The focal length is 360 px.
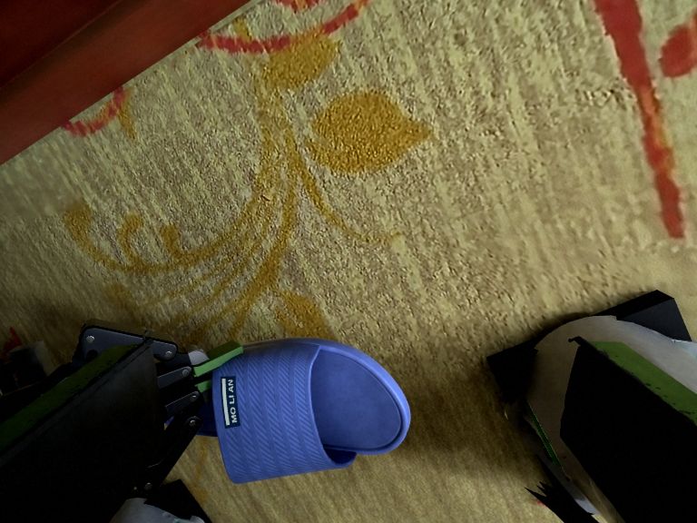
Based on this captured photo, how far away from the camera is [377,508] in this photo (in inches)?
18.00

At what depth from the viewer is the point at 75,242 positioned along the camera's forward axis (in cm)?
42.4

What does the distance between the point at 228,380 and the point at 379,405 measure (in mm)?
114

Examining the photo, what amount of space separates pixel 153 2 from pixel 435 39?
0.23m

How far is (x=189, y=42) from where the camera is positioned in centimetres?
34.8

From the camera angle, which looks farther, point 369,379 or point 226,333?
point 226,333

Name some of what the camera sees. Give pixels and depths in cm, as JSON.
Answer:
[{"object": "blue sandal", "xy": [278, 416], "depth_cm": 25.6}]

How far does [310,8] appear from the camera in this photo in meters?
0.33

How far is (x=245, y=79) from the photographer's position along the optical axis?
34.9cm

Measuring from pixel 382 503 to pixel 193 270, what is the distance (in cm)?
37.1

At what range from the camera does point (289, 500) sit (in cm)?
47.5

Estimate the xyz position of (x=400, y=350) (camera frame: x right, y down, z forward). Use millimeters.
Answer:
(58, 99, 397)

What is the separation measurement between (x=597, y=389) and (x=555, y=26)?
348 mm

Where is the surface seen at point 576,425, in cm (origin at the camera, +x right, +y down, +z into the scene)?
(4.5, 3.3, 7.2)

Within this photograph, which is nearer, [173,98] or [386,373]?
[386,373]

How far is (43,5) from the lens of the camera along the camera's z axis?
0.27 metres

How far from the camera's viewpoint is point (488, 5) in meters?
0.30
